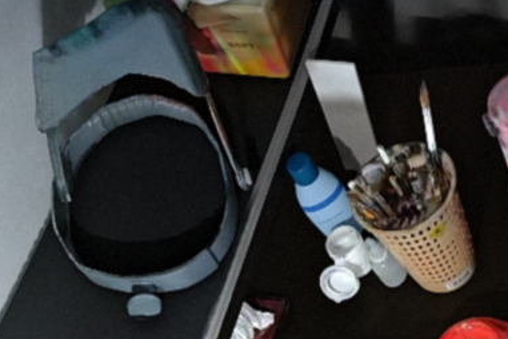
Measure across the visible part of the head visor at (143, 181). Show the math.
True span: about 25.2 cm
Edges: (74, 30), (191, 285)
Span in pixels = sqrt((191 - 74)^2 + (285 - 30)^2) = 281 px
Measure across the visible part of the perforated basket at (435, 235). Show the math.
True span: about 10.3 cm
Edges: (353, 215), (457, 178)
Span in pixels = sqrt((457 - 353)^2 + (215 - 178)^2) = 110 px
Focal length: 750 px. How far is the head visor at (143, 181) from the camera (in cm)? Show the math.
Depth = focal length * true span / span in pixels = 750 * 25.2 / 281 = 67.3 cm
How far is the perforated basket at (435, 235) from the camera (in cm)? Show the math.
Depth = focal length * true span / span in pixels = 750 * 10.3 / 110 = 70.2 cm
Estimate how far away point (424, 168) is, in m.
0.75
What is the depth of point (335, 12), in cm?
89.5
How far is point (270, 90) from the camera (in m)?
0.80
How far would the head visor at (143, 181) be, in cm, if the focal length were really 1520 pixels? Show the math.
Depth = focal length * true span / span in pixels = 1520 * 25.2 / 281 = 136.3 cm
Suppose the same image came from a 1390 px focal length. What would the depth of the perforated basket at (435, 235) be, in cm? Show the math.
Depth = focal length * true span / span in pixels = 1390 * 10.3 / 110 = 130.2 cm
